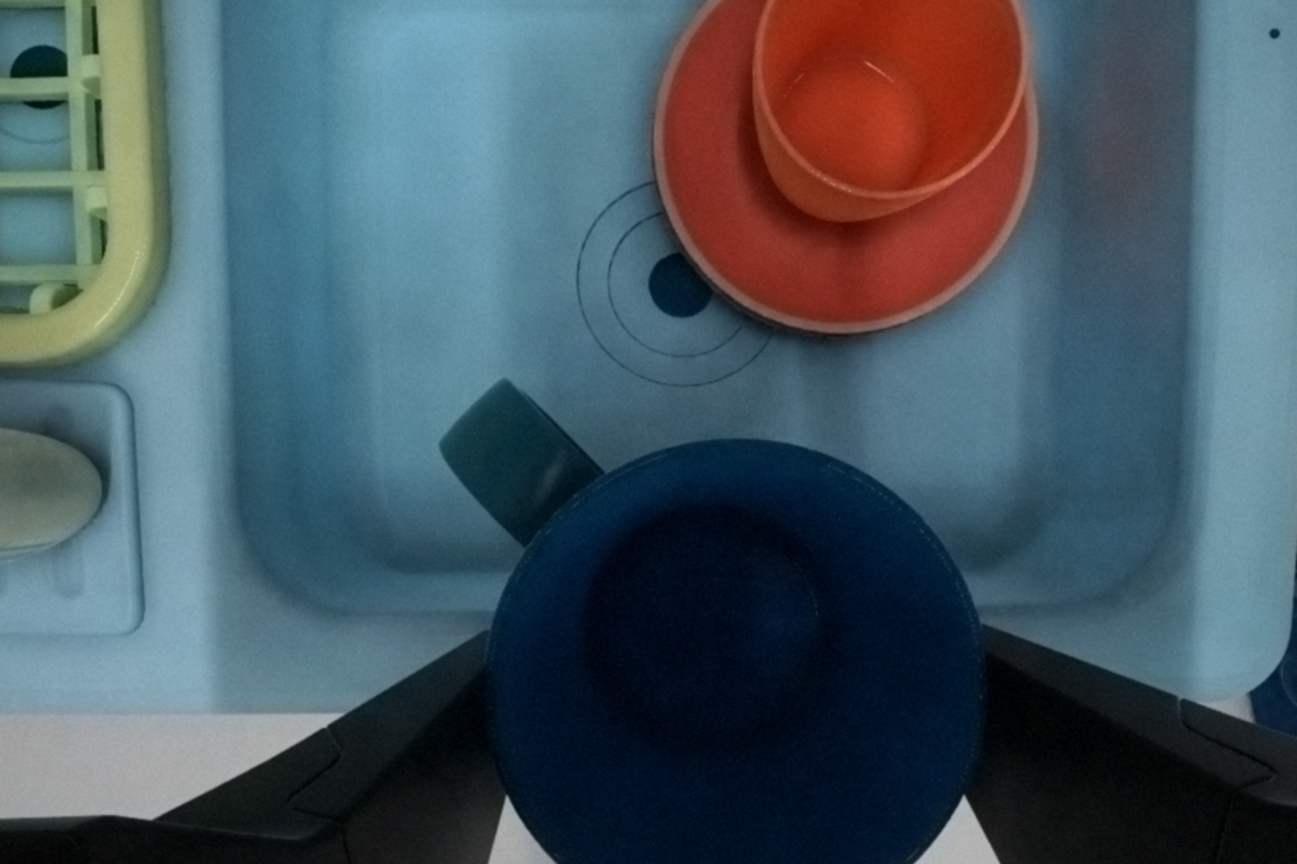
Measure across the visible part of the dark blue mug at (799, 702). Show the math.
Actual span ≈ 5.8 cm
Endpoints: (490, 629), (981, 745)
Span in the image = √((981 - 490)² + (745 - 629)²) = 505 px
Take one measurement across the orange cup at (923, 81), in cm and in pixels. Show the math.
Actual span ≈ 5.8 cm
Endpoints: (758, 26), (1015, 113)
Span in the image = √((1015 - 758)² + (113 - 26)²) = 271 px
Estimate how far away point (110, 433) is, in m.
0.160
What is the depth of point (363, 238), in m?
0.216
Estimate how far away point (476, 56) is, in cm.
21.4
